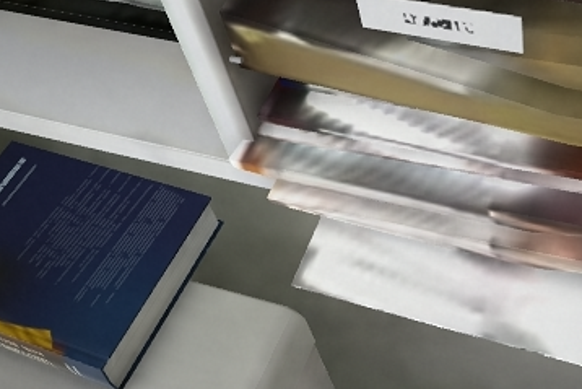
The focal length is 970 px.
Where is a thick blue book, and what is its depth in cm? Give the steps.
Position in the image: (31, 285)
Edges: (19, 354), (92, 163)
Size in the image = sqrt((92 - 19)^2 + (354 - 163)^2) = 204 px
Real size ≈ 19.4 cm
Depth = focal length * real size / size in the image = 970 * 19.4 / 204 = 92.2 cm
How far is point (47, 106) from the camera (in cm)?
47.9
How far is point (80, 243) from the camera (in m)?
0.88
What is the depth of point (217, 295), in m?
0.87
